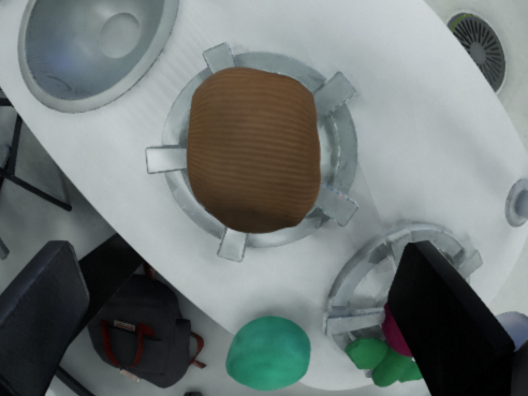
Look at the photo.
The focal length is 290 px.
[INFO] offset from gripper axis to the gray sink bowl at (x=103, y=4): Left 14 centimetres, up 12 centimetres
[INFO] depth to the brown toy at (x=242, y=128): 10 centimetres
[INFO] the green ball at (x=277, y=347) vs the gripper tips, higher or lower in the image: Lower
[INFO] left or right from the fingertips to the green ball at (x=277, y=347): Right
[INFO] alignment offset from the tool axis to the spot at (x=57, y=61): Left 18 centimetres, up 7 centimetres
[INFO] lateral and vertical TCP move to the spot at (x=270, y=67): Right 2 centimetres, up 5 centimetres
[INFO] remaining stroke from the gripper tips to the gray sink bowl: 23 centimetres
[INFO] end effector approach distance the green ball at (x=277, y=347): 5 centimetres
